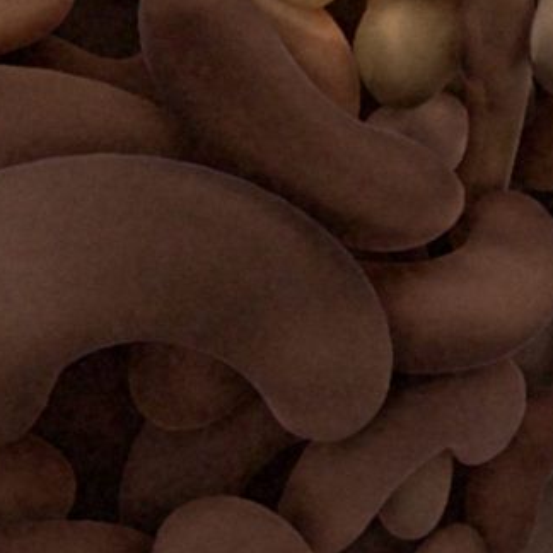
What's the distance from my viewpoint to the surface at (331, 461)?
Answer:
12.7cm.
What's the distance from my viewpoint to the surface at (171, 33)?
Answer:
10.7cm.
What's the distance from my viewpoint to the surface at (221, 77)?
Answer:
10.2cm.
